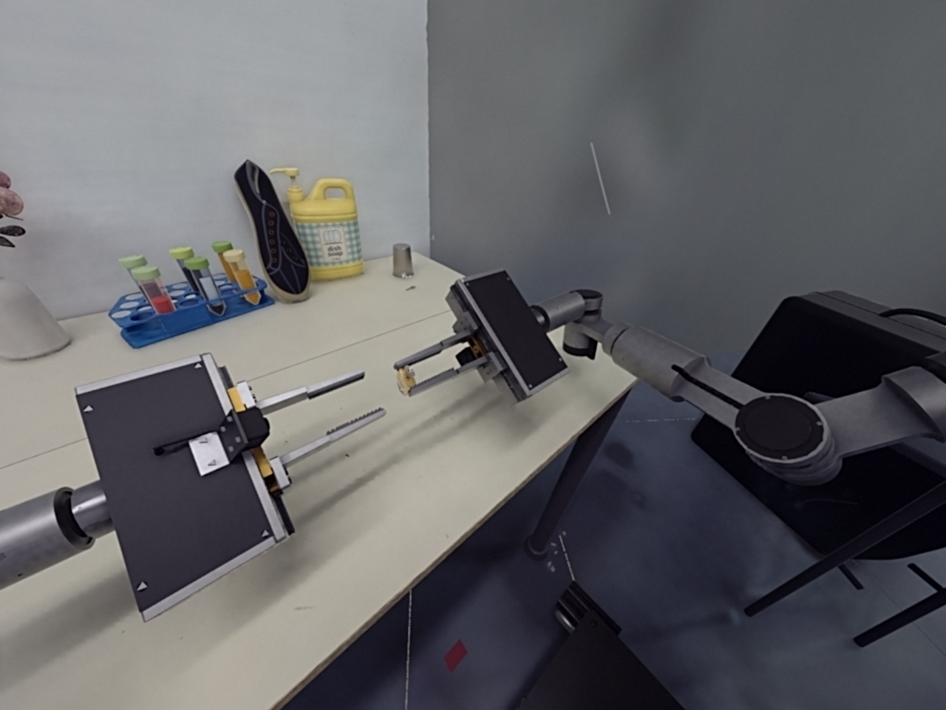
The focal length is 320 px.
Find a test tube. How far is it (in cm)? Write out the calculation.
Pixel: (160, 296)
Edges: (149, 279), (166, 313)
Size in pixels = √((166 − 149)² + (313 − 279)²) = 38 px
True size ≈ 6.2 cm
Distance from the camera = focal length × true size / size in pixels = 320 × 6.2 / 38 = 52.2 cm
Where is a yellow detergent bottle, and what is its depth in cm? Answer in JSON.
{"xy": [336, 252], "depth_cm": 80.3}
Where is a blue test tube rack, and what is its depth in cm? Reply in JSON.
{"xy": [137, 330], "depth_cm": 59.2}
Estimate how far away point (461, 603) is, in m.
0.911
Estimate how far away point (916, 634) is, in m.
0.924
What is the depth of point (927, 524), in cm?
86.5
